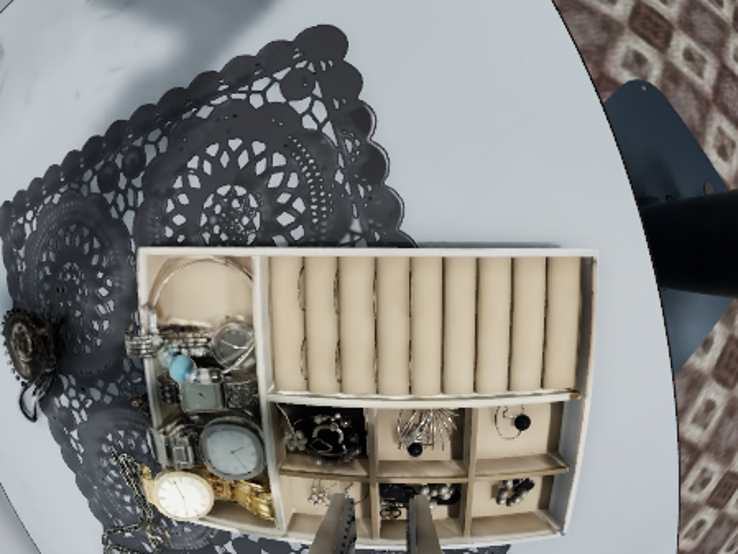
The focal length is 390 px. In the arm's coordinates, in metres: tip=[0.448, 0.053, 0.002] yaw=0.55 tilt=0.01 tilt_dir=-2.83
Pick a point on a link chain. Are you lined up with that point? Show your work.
Link chain: pixel (137, 497)
Spot straight below the gripper: (387, 452)
Offset right in the picture ≈ -0.172 m
Offset up in the picture ≈ -0.063 m
Picture right, in the arm's axes = (cos(yaw), sin(yaw)) = (cos(0.55), sin(0.55)) = (0.853, 0.523)
Picture up, in the arm's axes = (-sin(yaw), cos(yaw)) = (-0.523, 0.853)
Move = offset right * picture right + offset up * picture up = -0.172 * (0.853, 0.523) + (-0.063) * (-0.523, 0.853) = (-0.114, -0.144) m
Target = tip + move = (0.448, 0.053) + (-0.114, -0.144) = (0.334, -0.091) m
Length of the move = sqrt((-0.114)^2 + (-0.144)^2) = 0.184 m
Lined up (within 0.02 m)? 0.184 >= 0.02, so no
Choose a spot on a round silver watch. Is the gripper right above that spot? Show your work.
Round silver watch: pixel (242, 441)
Spot straight below the gripper: (387, 452)
Offset right in the picture ≈ -0.072 m
Offset up in the picture ≈ 0.008 m
Picture right, in the arm's axes = (cos(yaw), sin(yaw)) = (cos(0.55), sin(0.55)) = (0.853, 0.523)
Picture up, in the arm's axes = (-sin(yaw), cos(yaw)) = (-0.523, 0.853)
Move = offset right * picture right + offset up * picture up = -0.072 * (0.853, 0.523) + 0.008 * (-0.523, 0.853) = (-0.066, -0.031) m
Target = tip + move = (0.448, 0.053) + (-0.066, -0.031) = (0.382, 0.022) m
Length of the move = sqrt((-0.066)^2 + (-0.031)^2) = 0.073 m
Lined up (within 0.02 m)? 0.073 >= 0.02, so no
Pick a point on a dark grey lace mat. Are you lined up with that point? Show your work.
Dark grey lace mat: pixel (61, 212)
Spot straight below the gripper: (387, 452)
Offset right in the picture ≈ -0.218 m
Offset up in the picture ≈ 0.129 m
Picture right, in the arm's axes = (cos(yaw), sin(yaw)) = (cos(0.55), sin(0.55)) = (0.853, 0.523)
Picture up, in the arm's axes = (-sin(yaw), cos(yaw)) = (-0.523, 0.853)
Move = offset right * picture right + offset up * picture up = -0.218 * (0.853, 0.523) + 0.129 * (-0.523, 0.853) = (-0.253, -0.004) m
Target = tip + move = (0.448, 0.053) + (-0.253, -0.004) = (0.195, 0.049) m
Length of the move = sqrt((-0.253)^2 + (-0.004)^2) = 0.253 m
Lined up (within 0.02 m)? 0.253 >= 0.02, so no
